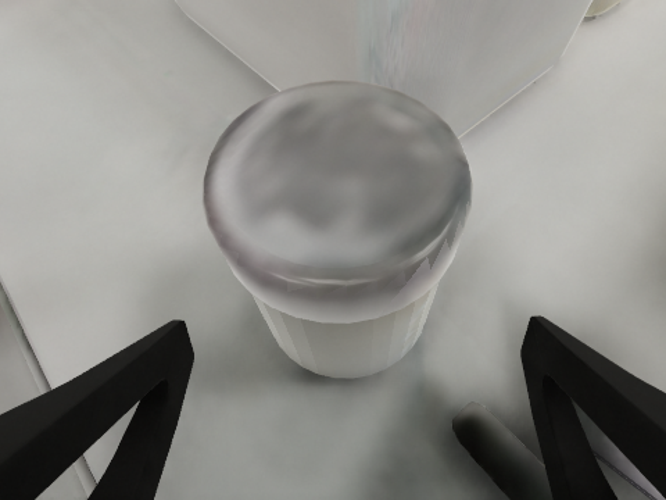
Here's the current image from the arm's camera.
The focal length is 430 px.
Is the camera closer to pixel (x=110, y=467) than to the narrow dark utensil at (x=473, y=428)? Yes
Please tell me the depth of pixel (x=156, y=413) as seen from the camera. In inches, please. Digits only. 4
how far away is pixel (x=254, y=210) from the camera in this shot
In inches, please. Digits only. 4
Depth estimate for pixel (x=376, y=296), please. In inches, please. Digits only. 3
